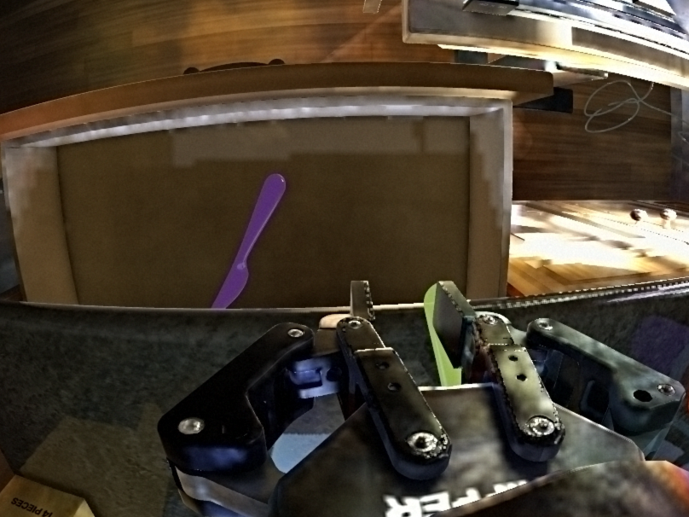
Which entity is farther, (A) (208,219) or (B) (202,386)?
(A) (208,219)

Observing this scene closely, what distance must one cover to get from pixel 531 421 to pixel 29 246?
0.458 m

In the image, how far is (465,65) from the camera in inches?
10.04

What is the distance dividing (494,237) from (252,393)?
0.288 metres

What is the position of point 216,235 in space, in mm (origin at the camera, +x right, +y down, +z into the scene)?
(-134, -23, 401)

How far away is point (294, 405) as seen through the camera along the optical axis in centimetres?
11.9

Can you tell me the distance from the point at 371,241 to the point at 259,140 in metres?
0.152

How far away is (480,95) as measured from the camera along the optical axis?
29.0 centimetres

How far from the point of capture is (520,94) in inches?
10.61

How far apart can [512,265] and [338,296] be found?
18.9cm

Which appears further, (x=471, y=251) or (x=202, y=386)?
(x=471, y=251)

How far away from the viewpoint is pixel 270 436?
0.103 metres

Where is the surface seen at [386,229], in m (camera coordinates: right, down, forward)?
(0.043, -0.030, 0.401)

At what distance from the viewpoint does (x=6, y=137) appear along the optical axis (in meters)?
0.283

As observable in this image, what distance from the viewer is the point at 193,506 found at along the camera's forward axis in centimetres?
7.8

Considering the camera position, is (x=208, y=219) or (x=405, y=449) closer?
(x=405, y=449)

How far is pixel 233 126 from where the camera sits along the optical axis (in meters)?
0.371
